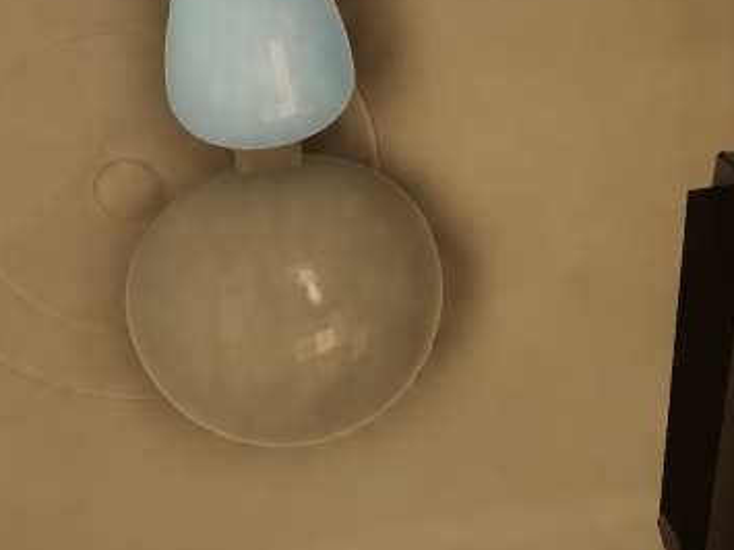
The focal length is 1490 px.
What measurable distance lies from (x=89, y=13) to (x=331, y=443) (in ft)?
0.202

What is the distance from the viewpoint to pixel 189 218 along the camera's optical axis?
0.156 metres

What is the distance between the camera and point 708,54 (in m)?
0.162

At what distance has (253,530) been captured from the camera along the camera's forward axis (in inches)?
7.50

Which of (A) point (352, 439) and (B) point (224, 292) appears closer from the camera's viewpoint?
(B) point (224, 292)

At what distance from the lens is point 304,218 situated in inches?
6.06

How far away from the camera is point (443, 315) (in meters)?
0.176

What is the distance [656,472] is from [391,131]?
58 mm

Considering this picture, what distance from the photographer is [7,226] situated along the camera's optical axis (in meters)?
0.167

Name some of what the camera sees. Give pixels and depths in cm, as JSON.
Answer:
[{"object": "toy scoop", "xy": [257, 323], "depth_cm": 15.3}]

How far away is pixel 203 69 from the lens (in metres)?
0.143

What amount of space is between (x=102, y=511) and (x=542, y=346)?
0.060m

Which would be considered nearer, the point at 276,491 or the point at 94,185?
the point at 94,185

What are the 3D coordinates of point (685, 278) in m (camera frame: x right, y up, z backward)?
(0.017, 0.000, -0.081)

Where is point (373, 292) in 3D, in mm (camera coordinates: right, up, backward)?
(1, -2, -155)

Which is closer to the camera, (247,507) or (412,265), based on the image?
(412,265)

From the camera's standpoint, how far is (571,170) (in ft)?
0.550
